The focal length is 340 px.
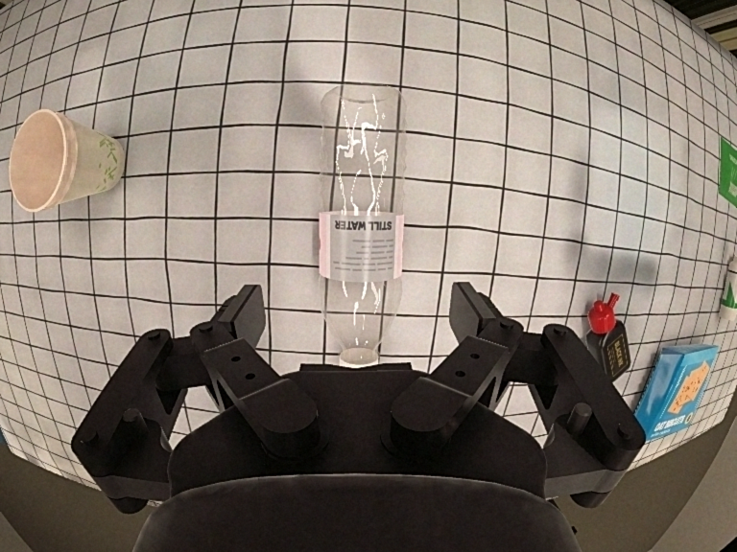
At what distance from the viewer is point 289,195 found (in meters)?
0.259

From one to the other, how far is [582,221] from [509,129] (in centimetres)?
11.5

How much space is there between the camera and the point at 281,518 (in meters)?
0.025

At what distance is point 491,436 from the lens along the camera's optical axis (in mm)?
65

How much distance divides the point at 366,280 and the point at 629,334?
1.103 ft

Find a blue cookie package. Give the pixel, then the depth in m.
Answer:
(672,391), 0.300 m

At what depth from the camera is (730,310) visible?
0.308 metres

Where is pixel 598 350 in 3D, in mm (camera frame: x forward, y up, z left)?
(288, -76, -235)

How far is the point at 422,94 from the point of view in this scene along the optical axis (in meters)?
0.247

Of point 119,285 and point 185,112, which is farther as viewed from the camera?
point 119,285

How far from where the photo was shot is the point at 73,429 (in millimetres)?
297

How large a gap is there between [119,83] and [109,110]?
2.7 cm

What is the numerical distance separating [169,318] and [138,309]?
35 mm

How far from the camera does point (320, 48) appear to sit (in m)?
0.232

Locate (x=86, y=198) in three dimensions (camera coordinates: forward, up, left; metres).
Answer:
(0.240, 0.073, 0.267)

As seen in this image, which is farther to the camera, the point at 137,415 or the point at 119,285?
the point at 119,285

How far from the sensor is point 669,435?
390mm

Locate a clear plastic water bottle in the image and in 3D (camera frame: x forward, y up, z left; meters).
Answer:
(361, 112), at (0.193, 0.101, 0.004)

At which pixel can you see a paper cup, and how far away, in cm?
[43,144], 17.0 cm

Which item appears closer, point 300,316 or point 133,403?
point 133,403
